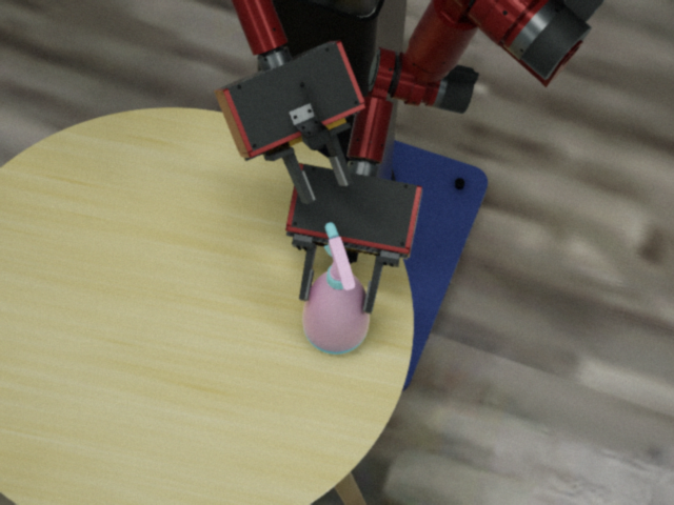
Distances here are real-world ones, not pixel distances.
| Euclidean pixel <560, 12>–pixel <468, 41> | 0.16 m. |
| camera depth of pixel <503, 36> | 2.67 m. |
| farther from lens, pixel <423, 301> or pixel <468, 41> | Pixel <423, 301>. |
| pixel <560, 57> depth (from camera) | 2.64 m. |
